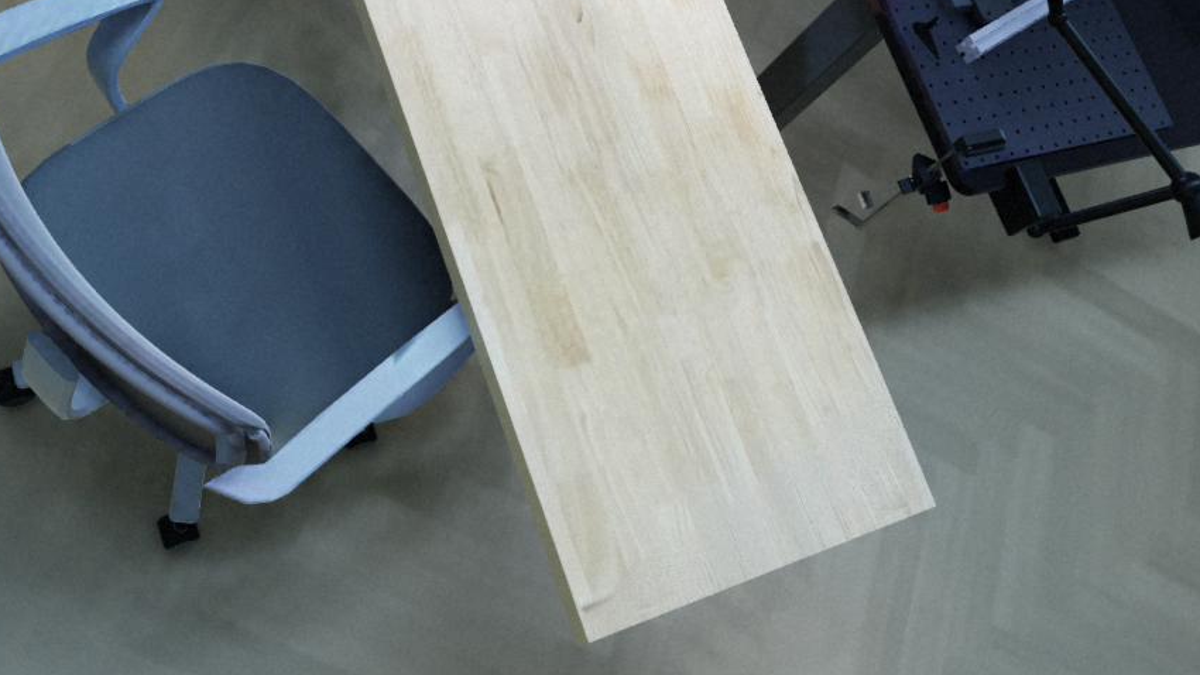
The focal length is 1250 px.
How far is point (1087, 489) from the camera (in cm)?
263.1
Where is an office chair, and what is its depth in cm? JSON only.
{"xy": [260, 326], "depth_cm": 154.7}
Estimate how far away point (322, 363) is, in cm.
156.0
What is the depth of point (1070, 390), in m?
2.708
